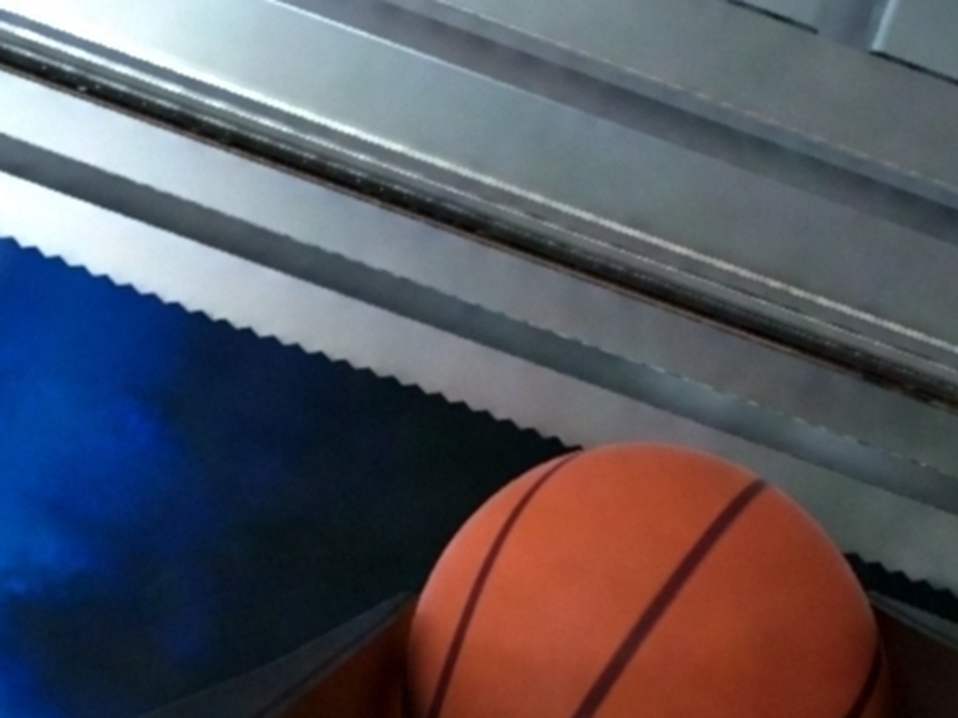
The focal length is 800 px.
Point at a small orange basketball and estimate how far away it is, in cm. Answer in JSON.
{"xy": [657, 612], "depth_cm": 8.2}
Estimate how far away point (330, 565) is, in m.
0.196
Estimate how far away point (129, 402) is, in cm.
19.6
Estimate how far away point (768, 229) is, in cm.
12.4
